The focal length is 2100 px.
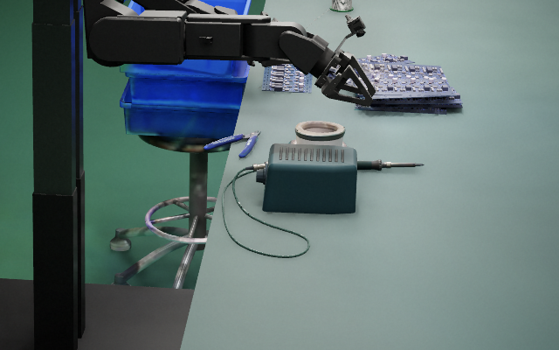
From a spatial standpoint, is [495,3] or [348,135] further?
[495,3]

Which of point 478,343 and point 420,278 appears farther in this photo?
point 420,278

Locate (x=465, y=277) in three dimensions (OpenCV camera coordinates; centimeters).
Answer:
(30.8, 17.0, 349.1)

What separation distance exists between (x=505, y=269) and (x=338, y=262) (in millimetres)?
280

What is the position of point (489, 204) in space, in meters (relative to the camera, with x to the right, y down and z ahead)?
(0.380, 0.053, 3.806)

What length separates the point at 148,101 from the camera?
15.869 feet

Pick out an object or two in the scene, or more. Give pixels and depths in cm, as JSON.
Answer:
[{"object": "blue handled cutting pliers", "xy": [250, 143], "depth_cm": 403.4}, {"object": "circuit board", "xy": [417, 86], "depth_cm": 429.4}, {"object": "stool", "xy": [198, 210], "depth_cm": 506.5}, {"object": "soldering iron", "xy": [376, 166], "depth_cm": 393.9}, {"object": "teal box", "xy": [305, 178], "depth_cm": 371.2}]

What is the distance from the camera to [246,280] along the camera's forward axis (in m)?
3.453

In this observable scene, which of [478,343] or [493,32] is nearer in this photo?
[478,343]

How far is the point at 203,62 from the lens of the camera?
477.3 cm

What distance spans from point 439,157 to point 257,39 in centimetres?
49.6

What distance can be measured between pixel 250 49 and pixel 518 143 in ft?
2.157

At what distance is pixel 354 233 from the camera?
3658 mm

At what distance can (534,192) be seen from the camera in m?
3.871

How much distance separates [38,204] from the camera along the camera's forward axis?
411.6 centimetres

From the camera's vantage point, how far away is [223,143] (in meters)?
4.047

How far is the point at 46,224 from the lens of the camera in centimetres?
413.0

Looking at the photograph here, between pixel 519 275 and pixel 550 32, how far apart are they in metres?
1.423
